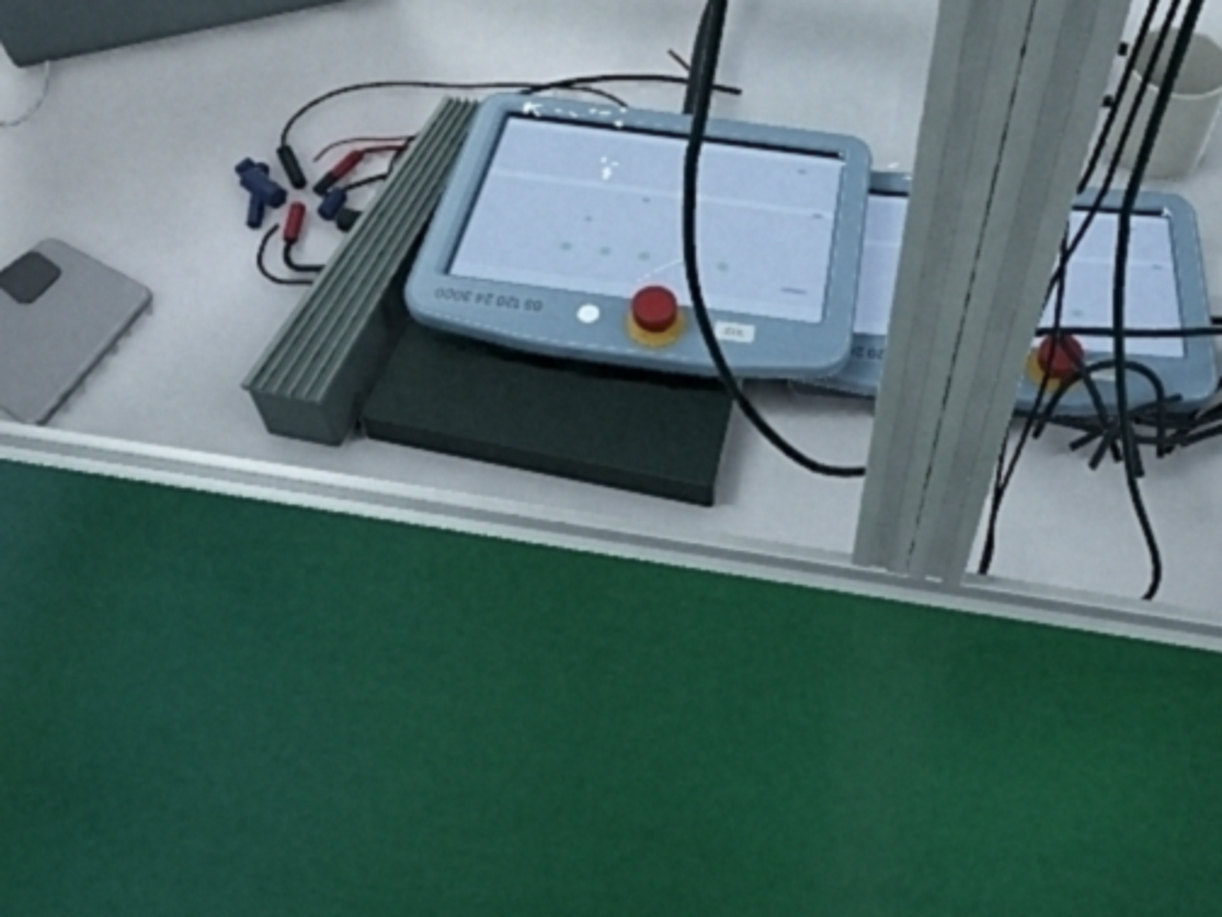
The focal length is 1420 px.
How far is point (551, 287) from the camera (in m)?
0.963
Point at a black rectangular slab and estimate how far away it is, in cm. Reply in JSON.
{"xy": [629, 442], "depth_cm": 94.3}
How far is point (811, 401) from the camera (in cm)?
100.4
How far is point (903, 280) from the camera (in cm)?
46.3
